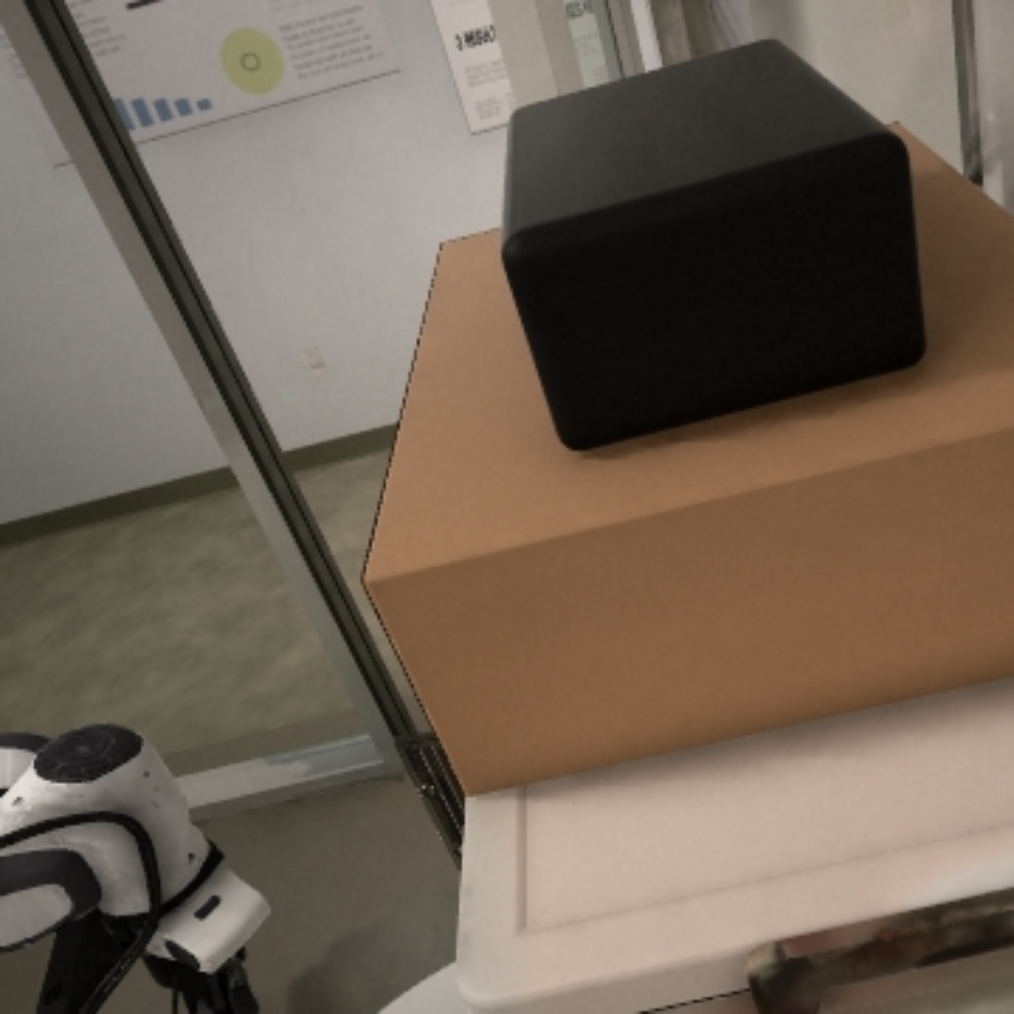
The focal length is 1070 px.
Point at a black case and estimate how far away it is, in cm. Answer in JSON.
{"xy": [733, 204], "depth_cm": 30.3}
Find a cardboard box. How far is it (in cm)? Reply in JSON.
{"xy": [956, 463], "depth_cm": 30.7}
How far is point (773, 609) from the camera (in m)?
0.33
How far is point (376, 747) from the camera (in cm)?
267.4
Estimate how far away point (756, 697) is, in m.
0.35
